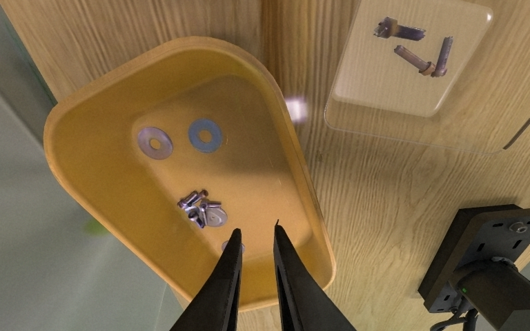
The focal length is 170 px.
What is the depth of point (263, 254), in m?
0.24
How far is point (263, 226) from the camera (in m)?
0.22
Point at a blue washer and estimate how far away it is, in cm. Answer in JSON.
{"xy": [214, 143], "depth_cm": 16.4}
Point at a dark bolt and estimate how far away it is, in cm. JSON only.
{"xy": [387, 31], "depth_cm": 11.9}
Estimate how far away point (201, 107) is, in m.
0.15
